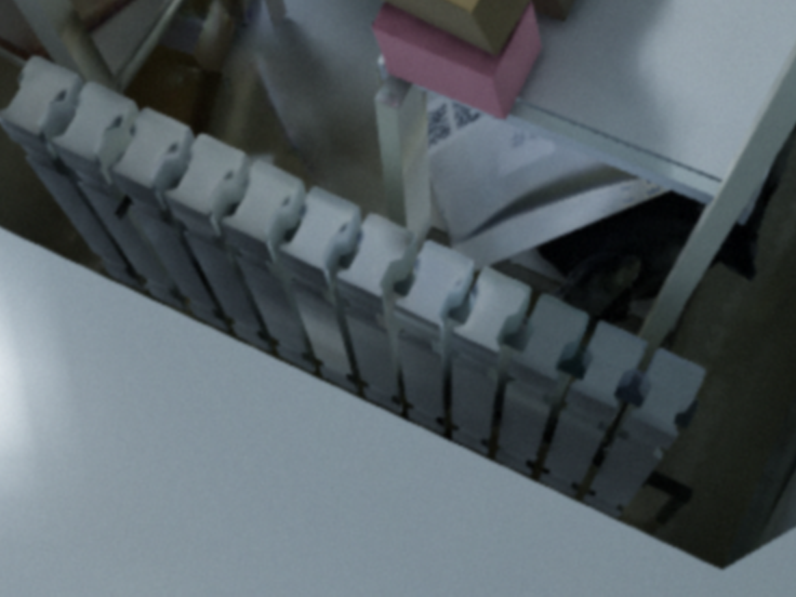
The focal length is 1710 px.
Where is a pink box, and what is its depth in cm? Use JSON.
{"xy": [422, 59], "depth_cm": 163.1}
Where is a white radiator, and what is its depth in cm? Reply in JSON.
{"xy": [184, 191], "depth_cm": 185.6}
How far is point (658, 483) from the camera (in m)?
2.365
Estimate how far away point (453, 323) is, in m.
1.997
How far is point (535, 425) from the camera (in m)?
2.094
